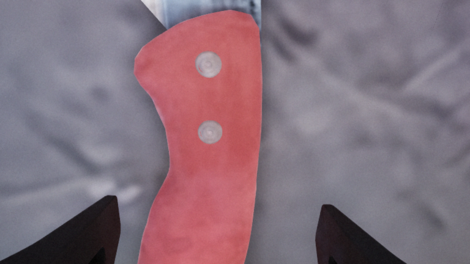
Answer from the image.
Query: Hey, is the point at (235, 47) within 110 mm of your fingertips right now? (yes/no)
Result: yes
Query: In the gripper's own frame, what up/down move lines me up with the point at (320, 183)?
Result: 12 mm down
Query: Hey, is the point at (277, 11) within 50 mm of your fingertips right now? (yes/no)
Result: no
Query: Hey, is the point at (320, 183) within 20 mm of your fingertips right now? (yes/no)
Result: no
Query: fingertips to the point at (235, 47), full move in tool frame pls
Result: 5 mm right, then 44 mm up, then 21 mm forward
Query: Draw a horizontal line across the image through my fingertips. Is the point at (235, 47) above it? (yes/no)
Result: yes
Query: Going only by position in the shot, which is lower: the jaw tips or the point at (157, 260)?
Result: the point at (157, 260)
